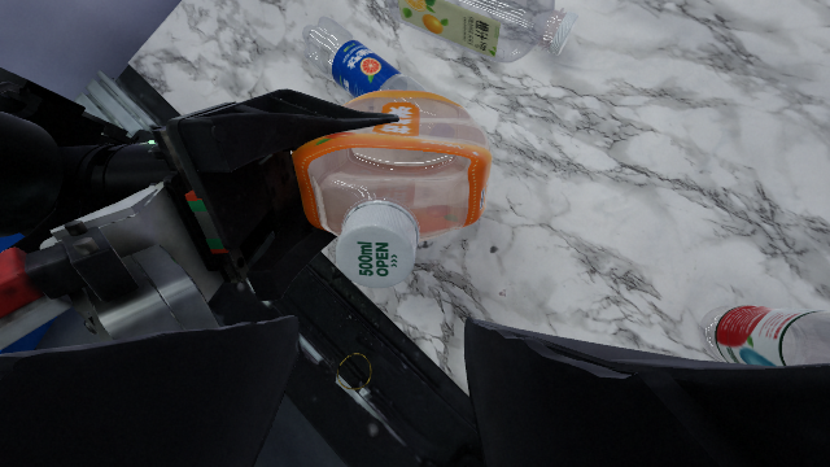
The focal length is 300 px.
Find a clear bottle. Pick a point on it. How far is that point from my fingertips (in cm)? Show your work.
Where the fingertips would meet: at (377, 312), depth ≈ 8.9 cm
Clear bottle: at (450, 179), depth ≈ 13.8 cm
Forward = object depth - fingertip depth = 13.8 - 8.9 = 4.9 cm
Right of the fingertips ≈ 2.7 cm
Down from the fingertips ≈ -4.8 cm
Straight-line distance = √(forward² + right² + down²) = √(4.9² + 2.7² + (-4.8)²) = 7.4 cm
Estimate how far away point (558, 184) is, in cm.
34.5
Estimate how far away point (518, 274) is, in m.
0.337
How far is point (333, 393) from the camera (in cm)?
34.9
